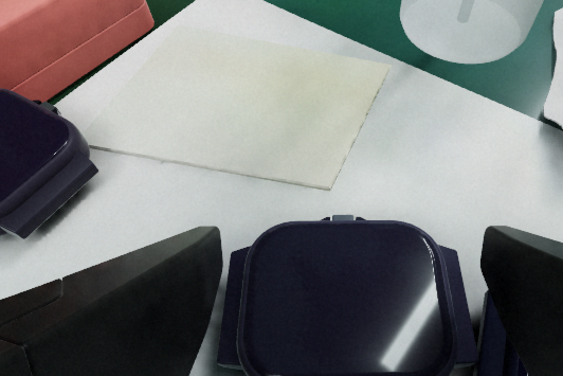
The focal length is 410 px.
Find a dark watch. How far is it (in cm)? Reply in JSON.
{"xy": [333, 314], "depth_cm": 9.5}
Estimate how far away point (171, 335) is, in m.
0.064
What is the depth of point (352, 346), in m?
0.091
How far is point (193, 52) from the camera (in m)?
0.168
